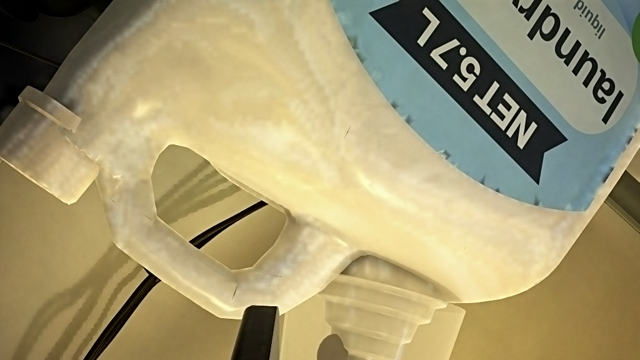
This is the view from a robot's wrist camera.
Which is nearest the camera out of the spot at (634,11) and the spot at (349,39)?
The spot at (349,39)
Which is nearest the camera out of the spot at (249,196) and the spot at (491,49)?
The spot at (491,49)
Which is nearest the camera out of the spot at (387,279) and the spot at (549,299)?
The spot at (387,279)
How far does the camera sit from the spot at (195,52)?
0.249 m
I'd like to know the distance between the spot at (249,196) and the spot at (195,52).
0.319 m
